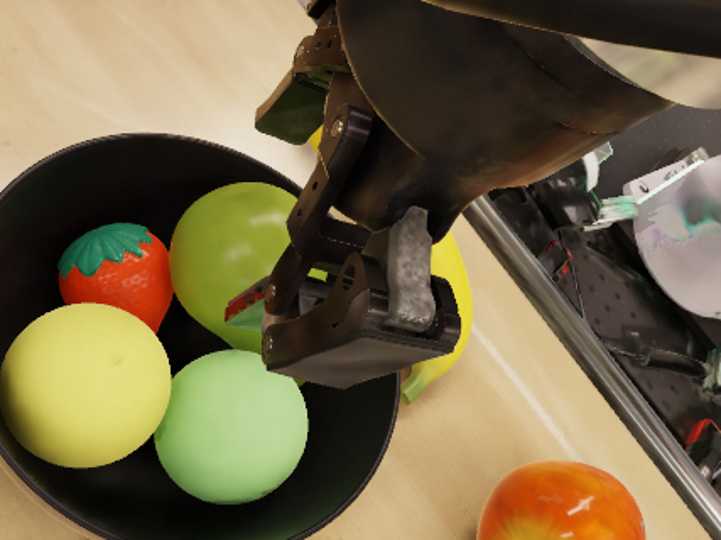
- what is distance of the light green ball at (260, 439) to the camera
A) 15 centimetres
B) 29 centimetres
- B)
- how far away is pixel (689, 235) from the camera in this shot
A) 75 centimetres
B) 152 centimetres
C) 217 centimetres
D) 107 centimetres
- A)
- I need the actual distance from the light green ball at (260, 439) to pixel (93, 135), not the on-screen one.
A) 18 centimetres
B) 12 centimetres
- A)
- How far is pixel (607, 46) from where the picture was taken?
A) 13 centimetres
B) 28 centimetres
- A)
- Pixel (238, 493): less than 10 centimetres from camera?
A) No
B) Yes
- A)
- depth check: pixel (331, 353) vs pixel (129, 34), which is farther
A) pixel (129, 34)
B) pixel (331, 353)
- A)
